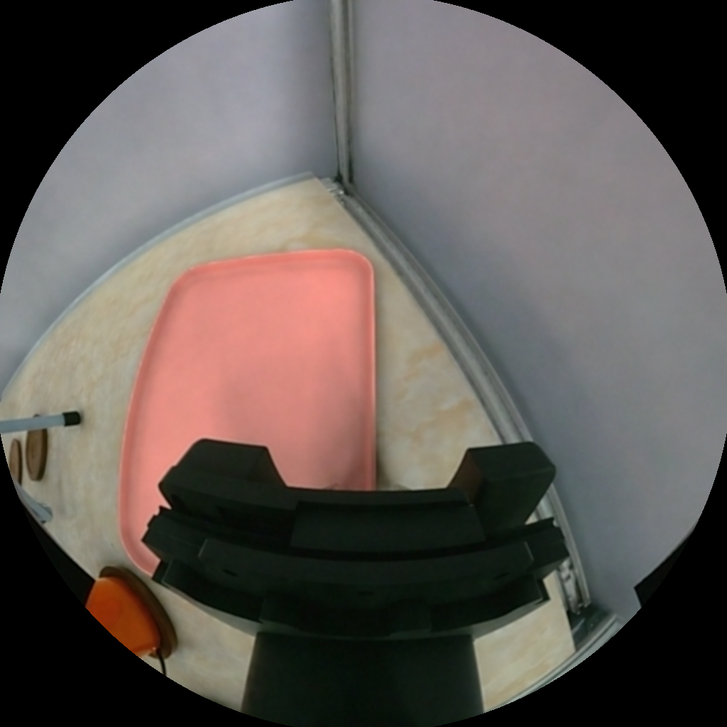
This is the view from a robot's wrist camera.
Which one is more in the foreground, pixel (251, 407) or pixel (299, 111)? -> Pixel (251, 407)
What depth would a depth sensor at the camera report for pixel (338, 255)? (Unit: inches) Write numbers in words. -> Nine inches
In three-dimensional space, how far apart are pixel (251, 407) and pixel (338, 255)? (Unit: inches) Write numbers in words. -> Six inches
how far away is pixel (539, 139) from pixel (314, 268)
(Unit: inches) Write numbers in words. -> Nine inches
what's the real distance pixel (594, 490) to pixel (637, 331)
(Unit: inches) Write numbers in words. -> Six inches
